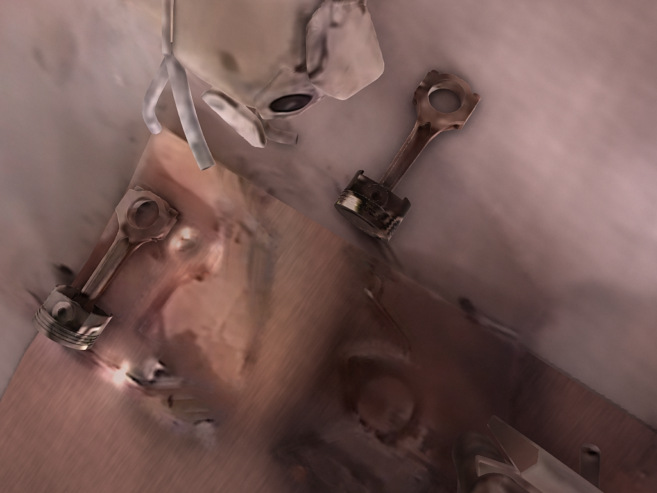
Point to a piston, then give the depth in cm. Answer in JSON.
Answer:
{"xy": [377, 208], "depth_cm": 44.4}

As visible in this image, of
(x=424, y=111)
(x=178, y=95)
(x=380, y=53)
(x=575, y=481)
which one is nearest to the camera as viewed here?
(x=575, y=481)

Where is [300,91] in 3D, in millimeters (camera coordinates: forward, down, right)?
(384, -134, -24)

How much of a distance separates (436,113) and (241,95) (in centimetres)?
21.7

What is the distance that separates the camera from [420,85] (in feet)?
1.598

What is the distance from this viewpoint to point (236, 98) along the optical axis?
1.274 ft

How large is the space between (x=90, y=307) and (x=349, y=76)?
0.396m

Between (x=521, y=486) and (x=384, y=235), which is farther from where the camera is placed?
(x=384, y=235)

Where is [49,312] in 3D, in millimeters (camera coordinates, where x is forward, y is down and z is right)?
(503, 75, -317)

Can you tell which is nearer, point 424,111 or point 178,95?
point 178,95

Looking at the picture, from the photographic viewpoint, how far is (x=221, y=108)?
45.3 centimetres

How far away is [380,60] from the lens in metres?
0.438

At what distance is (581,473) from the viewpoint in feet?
0.815

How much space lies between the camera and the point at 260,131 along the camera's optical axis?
0.478 m

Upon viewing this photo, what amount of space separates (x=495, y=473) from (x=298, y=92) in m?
0.316

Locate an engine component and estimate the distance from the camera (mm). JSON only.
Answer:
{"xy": [280, 56], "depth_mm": 358}

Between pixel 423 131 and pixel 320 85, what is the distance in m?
0.158

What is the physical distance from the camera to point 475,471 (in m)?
0.245

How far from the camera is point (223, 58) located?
0.376 m
